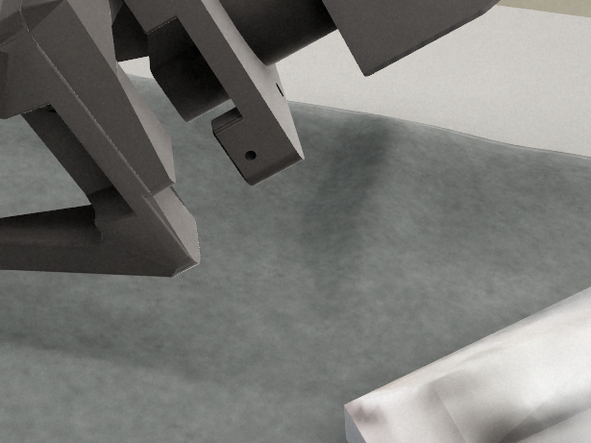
- What is the distance between pixel (212, 212) and pixel (278, 306), measured point to point, in cm?
= 4.8
- Which is closer: pixel (12, 69), pixel (212, 212)?
= pixel (12, 69)
- How much distance lies between pixel (564, 85) and pixel (332, 396), point to point, in cm?
= 22.3
- Check whether pixel (564, 85) lies at a greater depth than pixel (99, 368). Reply YES or NO.
= YES
- Looking at this photo, what's the depth of pixel (53, 329), in cm?
= 26.6
- Let me know the depth of pixel (278, 306). (in cm)
= 28.9
- I want to know how far pixel (332, 396) is from the camera. (in cm)
= 26.1
